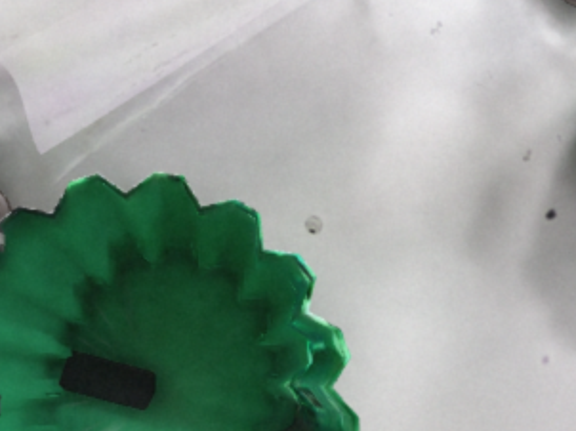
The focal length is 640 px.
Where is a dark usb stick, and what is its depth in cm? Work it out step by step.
Location: (81, 369)
Endpoints: (63, 368), (154, 393)
Apparent size = √((154 - 63)² + (393 - 368)²) = 94 px
Real size ≈ 4.5 cm
Depth = focal length × real size / apparent size = 640 × 4.5 / 94 = 30.6 cm
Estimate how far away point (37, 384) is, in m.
0.289
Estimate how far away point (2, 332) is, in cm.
25.4
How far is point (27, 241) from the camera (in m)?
0.247
